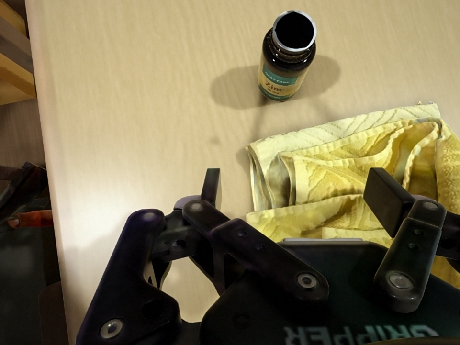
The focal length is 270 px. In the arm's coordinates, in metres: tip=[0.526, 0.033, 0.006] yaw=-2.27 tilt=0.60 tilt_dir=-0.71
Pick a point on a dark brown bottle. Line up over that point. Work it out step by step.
Dark brown bottle: pixel (276, 79)
Where the gripper would land: (270, 186)
Error right in the image: about 0.003 m
Error up in the image: about 0.096 m
Image right, in the arm's axes = (cos(yaw), sin(yaw)) = (cos(-2.27), sin(-2.27)) = (-0.644, -0.765)
Image up, in the arm's axes = (-sin(yaw), cos(yaw)) = (0.765, -0.644)
Move = error right * image right + error up * image up = 0.003 * (-0.644, -0.765) + 0.096 * (0.765, -0.644) = (0.072, -0.064) m
Goal = tip + move = (0.526, 0.033) + (0.072, -0.064) = (0.598, -0.031) m
Distance to move = sqrt(0.072^2 + (-0.064)^2) = 0.096 m
Lined up to begin with (within 0.02 m)? 0.096 >= 0.02, so no
